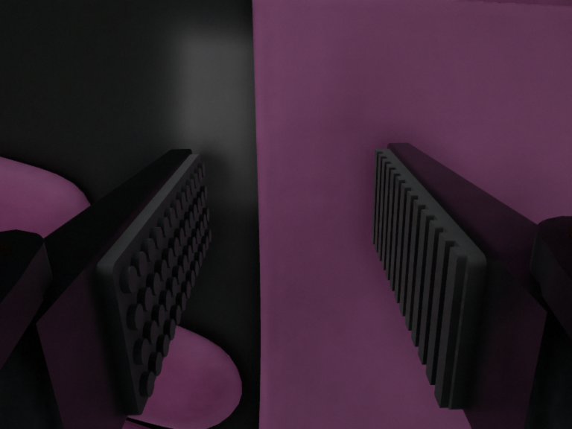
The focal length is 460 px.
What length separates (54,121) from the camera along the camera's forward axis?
0.120m

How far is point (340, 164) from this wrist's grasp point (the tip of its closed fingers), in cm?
2.2

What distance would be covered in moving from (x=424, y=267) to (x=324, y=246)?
0.058m

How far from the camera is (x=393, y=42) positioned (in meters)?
0.112

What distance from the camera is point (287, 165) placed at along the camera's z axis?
0.386 feet

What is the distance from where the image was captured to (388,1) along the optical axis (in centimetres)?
11.0

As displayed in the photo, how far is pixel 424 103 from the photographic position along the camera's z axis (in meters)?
0.115

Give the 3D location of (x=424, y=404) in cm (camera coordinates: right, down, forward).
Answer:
(3.9, 5.3, 12.9)

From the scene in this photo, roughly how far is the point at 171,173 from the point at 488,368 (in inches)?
2.38

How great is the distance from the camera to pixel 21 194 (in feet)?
0.377

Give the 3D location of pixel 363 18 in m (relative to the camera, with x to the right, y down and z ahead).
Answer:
(0.019, -0.047, 0.111)

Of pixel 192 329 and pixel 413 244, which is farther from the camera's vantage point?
pixel 192 329

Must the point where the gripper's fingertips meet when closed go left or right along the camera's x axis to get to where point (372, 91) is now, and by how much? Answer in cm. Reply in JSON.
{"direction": "right", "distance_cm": 2.0}

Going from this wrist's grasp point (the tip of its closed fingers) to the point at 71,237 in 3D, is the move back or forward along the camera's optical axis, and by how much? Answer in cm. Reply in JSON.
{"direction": "back", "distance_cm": 4.7}

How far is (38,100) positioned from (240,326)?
0.265ft

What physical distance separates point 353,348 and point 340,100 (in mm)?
67

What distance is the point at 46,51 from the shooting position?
0.116 metres

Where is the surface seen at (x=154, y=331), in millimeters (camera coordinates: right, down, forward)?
(-18, 16, 62)

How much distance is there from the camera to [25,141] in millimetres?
121

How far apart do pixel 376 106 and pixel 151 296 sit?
0.078 m

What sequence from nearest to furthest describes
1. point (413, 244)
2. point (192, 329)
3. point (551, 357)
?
1. point (551, 357)
2. point (413, 244)
3. point (192, 329)

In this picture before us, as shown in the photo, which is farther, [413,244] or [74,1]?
[74,1]

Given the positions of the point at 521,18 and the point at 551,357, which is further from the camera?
the point at 521,18

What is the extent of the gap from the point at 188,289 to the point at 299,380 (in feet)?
0.199

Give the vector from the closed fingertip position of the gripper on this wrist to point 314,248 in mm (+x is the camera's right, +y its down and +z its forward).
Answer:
(7, 12, 19)

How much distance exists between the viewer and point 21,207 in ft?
0.376

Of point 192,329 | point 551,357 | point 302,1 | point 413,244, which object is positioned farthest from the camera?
point 192,329
